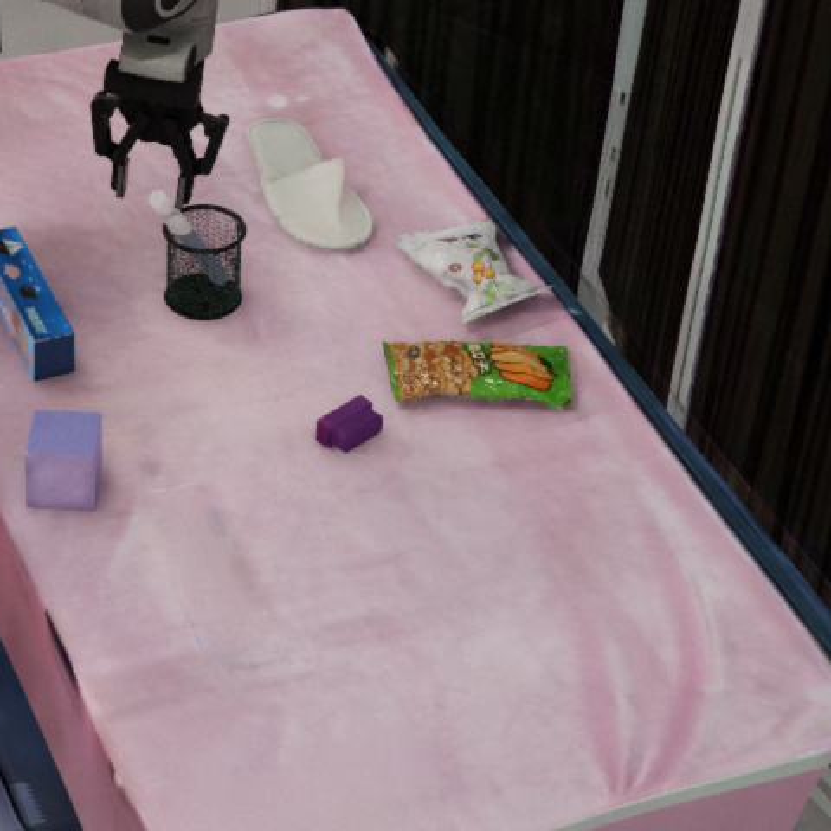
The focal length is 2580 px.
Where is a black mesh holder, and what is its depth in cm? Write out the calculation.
Pixel: (184, 295)
Edge pixels: (204, 204), (204, 320)
Span in the image = 320 − 204 = 116 px
True span ≈ 12.7 cm
Distance from the camera = focal length × true span ÷ span in the image = 2580 × 12.7 ÷ 116 = 282.5 cm
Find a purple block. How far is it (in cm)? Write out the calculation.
Pixel: (355, 426)
Edge pixels: (320, 443), (373, 411)
Span in the image = √((373 − 320)² + (443 − 411)²) = 62 px
True span ≈ 6.4 cm
Distance from the camera = focal length × true span ÷ span in the image = 2580 × 6.4 ÷ 62 = 266.3 cm
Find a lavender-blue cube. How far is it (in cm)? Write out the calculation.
Pixel: (56, 449)
Edge pixels: (63, 410), (63, 510)
Span in the image = 510 − 410 = 100 px
True span ≈ 9.9 cm
Distance from the camera = focal length × true span ÷ span in the image = 2580 × 9.9 ÷ 100 = 255.4 cm
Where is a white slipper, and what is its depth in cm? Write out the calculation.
Pixel: (331, 220)
Edge pixels: (268, 204), (342, 164)
Span in the image = √((342 − 268)² + (204 − 164)²) = 84 px
True span ≈ 9.8 cm
Distance from the camera = focal length × true span ÷ span in the image = 2580 × 9.8 ÷ 84 = 301.0 cm
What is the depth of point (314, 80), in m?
3.210
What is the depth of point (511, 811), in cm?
226.5
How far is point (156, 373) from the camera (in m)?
2.735
